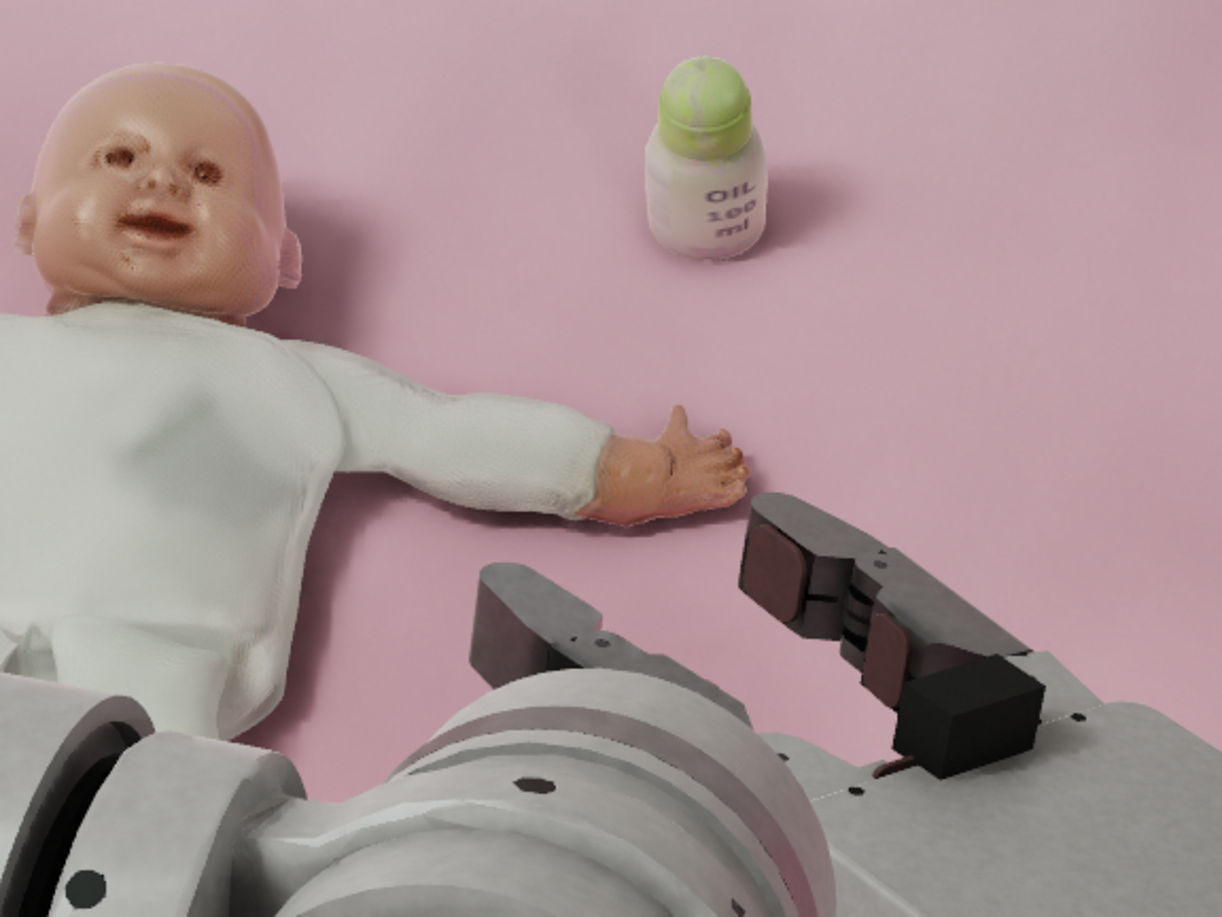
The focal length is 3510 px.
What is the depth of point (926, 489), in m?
1.524
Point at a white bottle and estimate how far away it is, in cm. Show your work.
Pixel: (730, 219)
Edge pixels: (647, 192), (765, 192)
Size in pixels = 765 - 647 = 118 px
Physical size ≈ 5.4 cm
Depth = focal length × physical size / size in pixels = 3510 × 5.4 / 118 = 160.6 cm
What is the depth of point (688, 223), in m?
1.599
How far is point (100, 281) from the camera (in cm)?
151.4
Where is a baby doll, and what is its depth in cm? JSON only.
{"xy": [151, 552], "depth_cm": 143.4}
